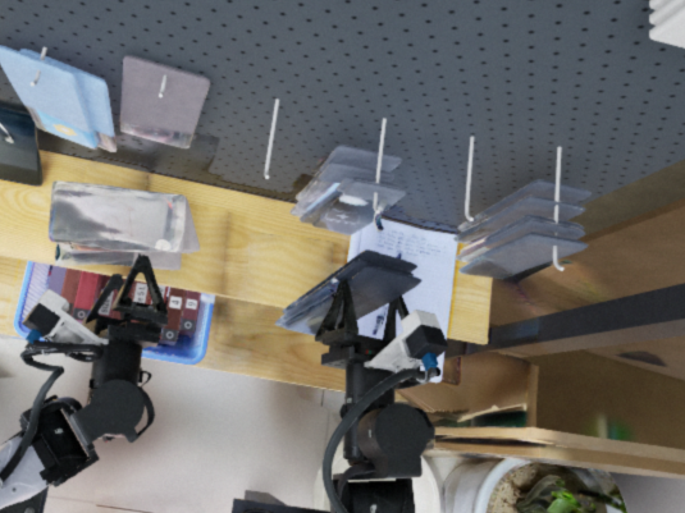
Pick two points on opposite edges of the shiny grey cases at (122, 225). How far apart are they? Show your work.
Actual size ≈ 21.2 cm
Endpoints: (48, 222), (194, 228)
Size in pixels = √((194 - 48)² + (228 - 222)²) = 146 px
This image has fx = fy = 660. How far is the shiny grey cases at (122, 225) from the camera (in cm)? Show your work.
Distance = focal length · actual size / size in pixels = 660 · 21.2 / 146 = 95.8 cm
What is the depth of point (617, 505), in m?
1.31
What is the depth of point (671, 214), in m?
0.85
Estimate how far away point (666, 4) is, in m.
0.47
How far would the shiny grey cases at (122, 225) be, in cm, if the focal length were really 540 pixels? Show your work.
Distance = focal length · actual size / size in pixels = 540 · 21.2 / 146 = 78.4 cm
